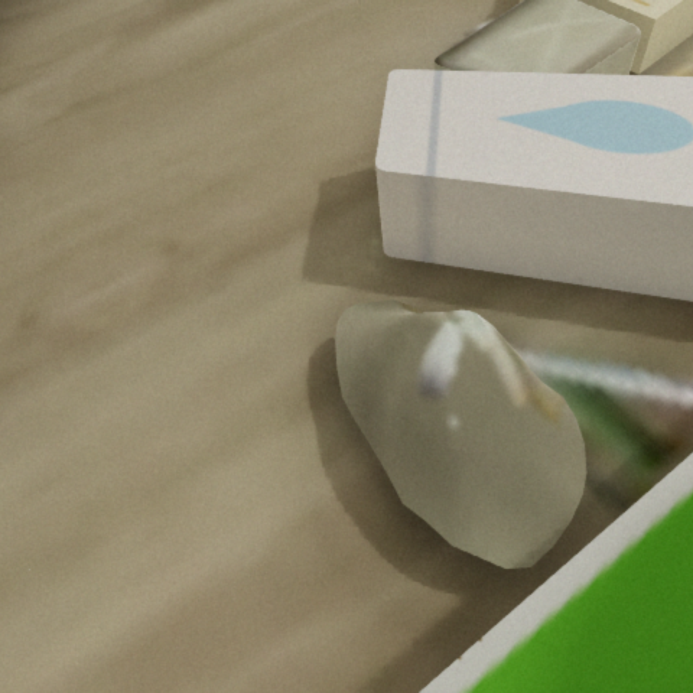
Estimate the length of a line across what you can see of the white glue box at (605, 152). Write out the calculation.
Real span ≈ 5.2 cm
Opposite edges: (586, 285), (617, 75)
Span in pixels = √((617 − 586)² + (285 − 75)²) = 212 px
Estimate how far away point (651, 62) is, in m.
0.20
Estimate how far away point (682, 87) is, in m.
0.14
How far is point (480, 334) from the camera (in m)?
0.12
